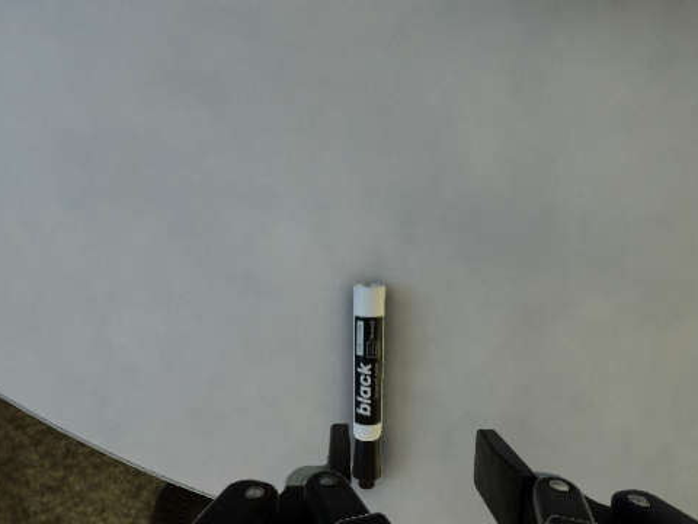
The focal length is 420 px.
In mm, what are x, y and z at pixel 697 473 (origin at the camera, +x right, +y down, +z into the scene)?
(238, 144, 278)

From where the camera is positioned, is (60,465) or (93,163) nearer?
(93,163)

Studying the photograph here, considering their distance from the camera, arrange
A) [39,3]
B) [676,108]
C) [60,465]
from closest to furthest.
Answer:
[39,3] < [676,108] < [60,465]

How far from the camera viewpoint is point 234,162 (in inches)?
10.01

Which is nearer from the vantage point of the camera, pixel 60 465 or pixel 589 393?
pixel 589 393

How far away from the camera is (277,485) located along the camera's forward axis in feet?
0.86

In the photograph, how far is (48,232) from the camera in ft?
0.82

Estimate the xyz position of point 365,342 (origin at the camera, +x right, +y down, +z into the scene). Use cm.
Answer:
(1.0, 4.7, 24.4)

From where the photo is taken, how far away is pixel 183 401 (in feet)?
0.84

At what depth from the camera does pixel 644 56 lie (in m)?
0.27

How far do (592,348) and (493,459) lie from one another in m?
0.17

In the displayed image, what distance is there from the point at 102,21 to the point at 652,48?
0.34 metres

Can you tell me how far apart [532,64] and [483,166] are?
72 mm

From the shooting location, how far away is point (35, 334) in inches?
9.90

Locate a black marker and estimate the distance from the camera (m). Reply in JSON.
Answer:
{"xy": [372, 390], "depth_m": 0.246}

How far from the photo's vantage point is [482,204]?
0.26 meters

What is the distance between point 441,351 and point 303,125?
16.4cm

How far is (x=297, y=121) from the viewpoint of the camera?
256 mm
